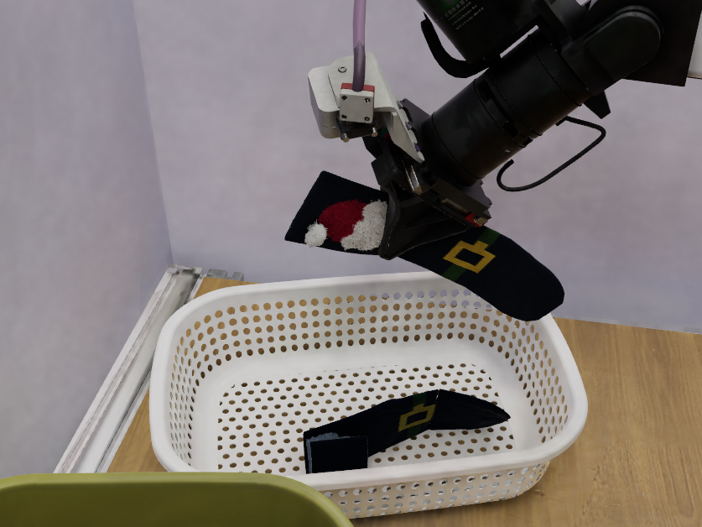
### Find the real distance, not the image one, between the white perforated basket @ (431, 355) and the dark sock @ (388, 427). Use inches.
I'd say 5.6 inches.

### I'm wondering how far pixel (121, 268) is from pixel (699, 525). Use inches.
Around 23.5 inches, point to point.

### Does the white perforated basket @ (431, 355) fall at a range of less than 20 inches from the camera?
No

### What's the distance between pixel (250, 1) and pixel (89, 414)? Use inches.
Estimated: 16.7 inches.

